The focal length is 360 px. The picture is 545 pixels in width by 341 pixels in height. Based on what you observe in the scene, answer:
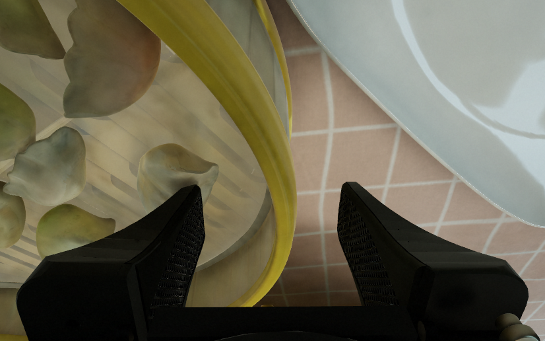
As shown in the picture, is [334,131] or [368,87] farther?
[334,131]

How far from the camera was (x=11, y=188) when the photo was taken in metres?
0.152

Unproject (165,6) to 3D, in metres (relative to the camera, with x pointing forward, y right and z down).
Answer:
(0.070, -0.021, -0.032)

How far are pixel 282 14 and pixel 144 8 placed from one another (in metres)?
0.083

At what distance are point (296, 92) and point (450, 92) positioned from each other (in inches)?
2.65

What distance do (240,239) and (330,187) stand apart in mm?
65

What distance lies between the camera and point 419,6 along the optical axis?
0.435ft

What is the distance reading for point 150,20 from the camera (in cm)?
7.1

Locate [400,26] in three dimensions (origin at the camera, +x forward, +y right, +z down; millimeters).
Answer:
(137, 48, -54)

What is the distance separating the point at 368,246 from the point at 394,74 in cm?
7.4

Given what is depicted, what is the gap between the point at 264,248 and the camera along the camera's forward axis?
0.562 ft

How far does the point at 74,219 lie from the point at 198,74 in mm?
119

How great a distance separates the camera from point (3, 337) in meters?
0.214

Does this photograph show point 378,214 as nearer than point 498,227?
Yes

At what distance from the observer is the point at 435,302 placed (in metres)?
0.080

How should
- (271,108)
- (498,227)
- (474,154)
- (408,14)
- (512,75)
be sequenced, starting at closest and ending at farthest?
1. (271,108)
2. (408,14)
3. (512,75)
4. (474,154)
5. (498,227)

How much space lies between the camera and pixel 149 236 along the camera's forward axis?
0.098 meters

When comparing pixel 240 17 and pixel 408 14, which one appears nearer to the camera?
pixel 240 17

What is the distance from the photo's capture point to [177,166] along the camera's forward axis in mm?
119

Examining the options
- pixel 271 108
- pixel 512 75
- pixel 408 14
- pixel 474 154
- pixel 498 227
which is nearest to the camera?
pixel 271 108

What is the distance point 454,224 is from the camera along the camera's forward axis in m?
0.251

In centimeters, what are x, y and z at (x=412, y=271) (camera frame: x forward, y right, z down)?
(8.0, 3.0, 2.2)

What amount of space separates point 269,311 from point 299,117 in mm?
123
